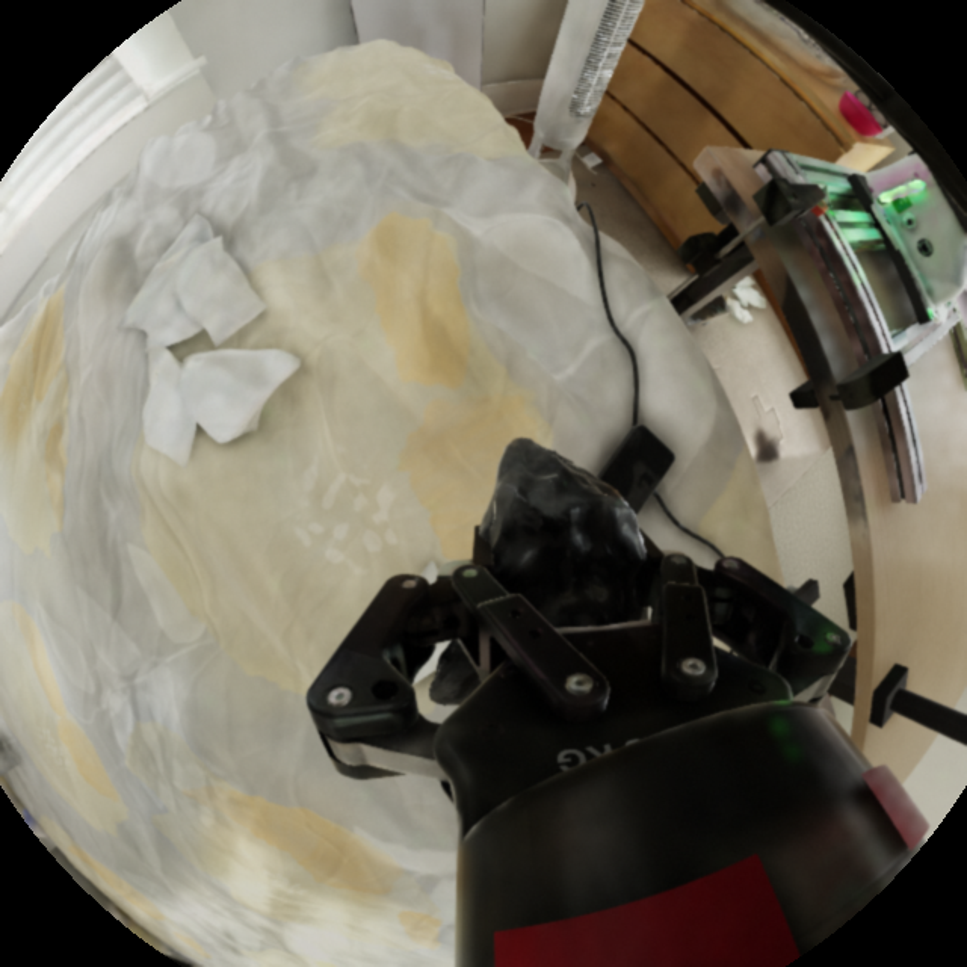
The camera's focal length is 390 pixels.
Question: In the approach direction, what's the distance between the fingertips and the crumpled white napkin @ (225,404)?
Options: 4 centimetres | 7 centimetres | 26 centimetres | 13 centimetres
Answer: 13 centimetres

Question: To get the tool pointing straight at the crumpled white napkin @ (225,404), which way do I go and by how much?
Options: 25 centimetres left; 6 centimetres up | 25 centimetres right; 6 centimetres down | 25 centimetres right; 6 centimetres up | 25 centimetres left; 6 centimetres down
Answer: 25 centimetres left; 6 centimetres up

